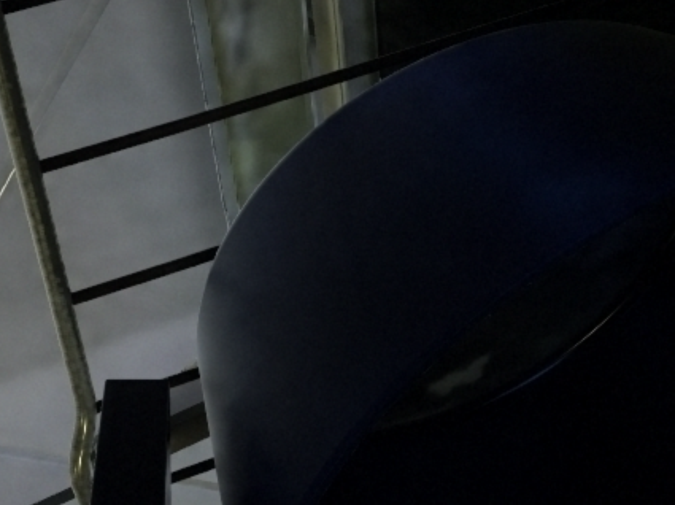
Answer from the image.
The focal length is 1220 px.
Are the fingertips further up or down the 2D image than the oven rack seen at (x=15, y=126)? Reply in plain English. The fingertips are further down in the 2D image.
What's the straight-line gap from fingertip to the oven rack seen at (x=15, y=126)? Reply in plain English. Distance from the fingertips to the oven rack seen at (x=15, y=126): 44 mm.
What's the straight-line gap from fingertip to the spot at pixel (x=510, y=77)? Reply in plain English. Distance from the fingertips to the spot at pixel (x=510, y=77): 52 mm.
